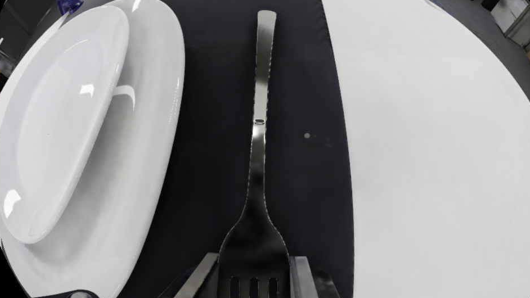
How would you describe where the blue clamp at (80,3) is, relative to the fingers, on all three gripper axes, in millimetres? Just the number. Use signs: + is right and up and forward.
-298, +261, +73
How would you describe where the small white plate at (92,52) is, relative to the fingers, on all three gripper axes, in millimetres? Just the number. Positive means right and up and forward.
-131, +118, +22
